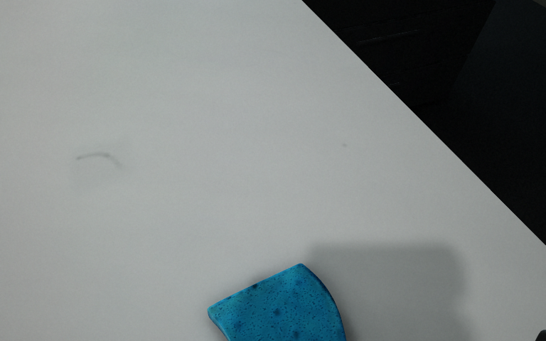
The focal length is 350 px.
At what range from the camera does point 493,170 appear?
1262 millimetres

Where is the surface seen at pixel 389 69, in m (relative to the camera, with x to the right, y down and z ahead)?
(0.403, -0.351, 1.201)

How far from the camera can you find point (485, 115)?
1.450 meters

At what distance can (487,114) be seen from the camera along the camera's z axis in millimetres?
1456

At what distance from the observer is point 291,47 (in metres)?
0.414

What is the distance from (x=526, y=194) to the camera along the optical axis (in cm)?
119.6

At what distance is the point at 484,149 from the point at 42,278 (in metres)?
1.466

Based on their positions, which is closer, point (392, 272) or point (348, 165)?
point (392, 272)

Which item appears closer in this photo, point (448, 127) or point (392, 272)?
point (392, 272)

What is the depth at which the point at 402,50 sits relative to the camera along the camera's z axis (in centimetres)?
115.5

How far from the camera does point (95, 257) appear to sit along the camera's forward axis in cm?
24.2

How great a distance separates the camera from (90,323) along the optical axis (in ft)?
0.704

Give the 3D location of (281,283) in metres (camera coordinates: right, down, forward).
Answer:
(0.006, 0.071, 0.217)

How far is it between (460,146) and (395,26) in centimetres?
55.8

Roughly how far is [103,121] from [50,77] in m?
0.102

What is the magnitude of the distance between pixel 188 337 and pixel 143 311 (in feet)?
0.113

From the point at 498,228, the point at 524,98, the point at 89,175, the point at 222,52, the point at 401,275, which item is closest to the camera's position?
the point at 401,275

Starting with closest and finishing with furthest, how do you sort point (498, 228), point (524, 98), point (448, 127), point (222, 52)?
point (498, 228), point (222, 52), point (448, 127), point (524, 98)

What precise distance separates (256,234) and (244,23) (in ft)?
1.000

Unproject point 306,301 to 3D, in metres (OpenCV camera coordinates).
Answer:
(0.020, 0.079, 0.210)

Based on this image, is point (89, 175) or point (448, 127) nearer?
point (89, 175)

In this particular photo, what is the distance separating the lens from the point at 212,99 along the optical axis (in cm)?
35.1

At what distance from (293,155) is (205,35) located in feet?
0.725
